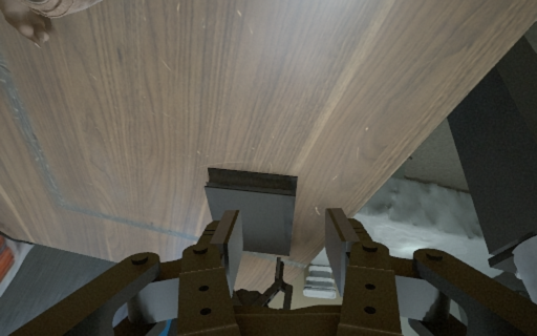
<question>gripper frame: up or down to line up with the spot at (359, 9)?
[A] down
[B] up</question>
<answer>B</answer>
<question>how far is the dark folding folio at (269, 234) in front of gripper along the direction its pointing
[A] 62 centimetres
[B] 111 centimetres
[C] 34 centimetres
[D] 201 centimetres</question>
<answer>C</answer>
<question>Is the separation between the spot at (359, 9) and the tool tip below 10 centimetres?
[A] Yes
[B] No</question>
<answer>B</answer>
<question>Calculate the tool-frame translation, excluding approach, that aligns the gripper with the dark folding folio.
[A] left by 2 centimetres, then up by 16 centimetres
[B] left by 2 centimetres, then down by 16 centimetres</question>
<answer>B</answer>
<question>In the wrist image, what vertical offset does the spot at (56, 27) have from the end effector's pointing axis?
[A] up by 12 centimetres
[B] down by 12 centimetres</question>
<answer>A</answer>
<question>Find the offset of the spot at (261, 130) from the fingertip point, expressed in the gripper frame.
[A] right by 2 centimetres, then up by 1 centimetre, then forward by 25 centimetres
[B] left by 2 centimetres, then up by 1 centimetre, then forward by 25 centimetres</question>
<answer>B</answer>
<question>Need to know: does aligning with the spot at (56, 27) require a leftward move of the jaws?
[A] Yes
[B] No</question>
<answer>A</answer>
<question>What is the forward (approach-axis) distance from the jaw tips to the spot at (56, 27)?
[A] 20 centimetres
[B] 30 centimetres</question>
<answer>A</answer>
